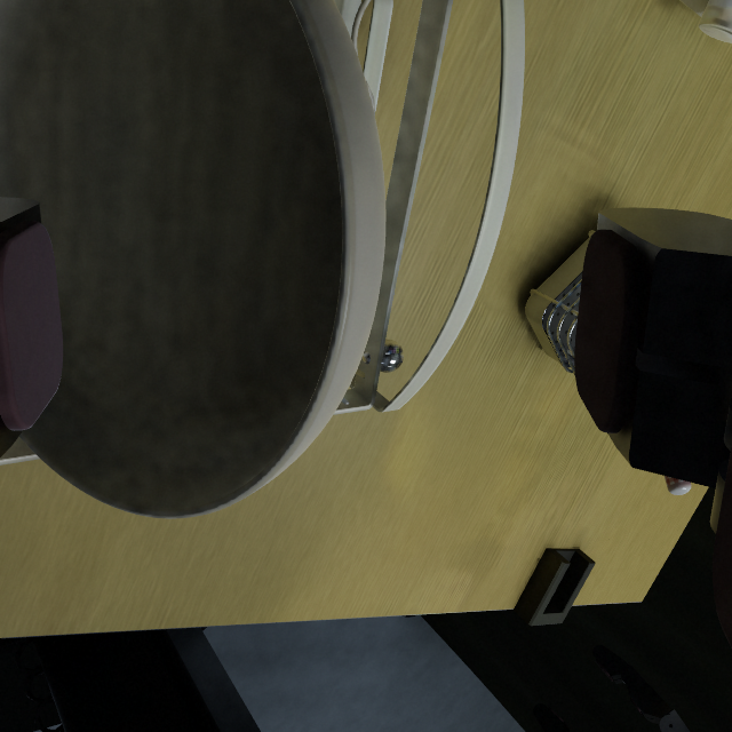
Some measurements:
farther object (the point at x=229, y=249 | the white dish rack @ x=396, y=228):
the white dish rack @ x=396, y=228
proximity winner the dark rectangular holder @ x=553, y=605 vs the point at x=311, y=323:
the point at x=311, y=323
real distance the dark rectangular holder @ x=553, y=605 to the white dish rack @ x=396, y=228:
54 centimetres
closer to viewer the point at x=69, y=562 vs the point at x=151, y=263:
the point at x=151, y=263
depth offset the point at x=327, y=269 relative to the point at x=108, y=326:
-7 centimetres
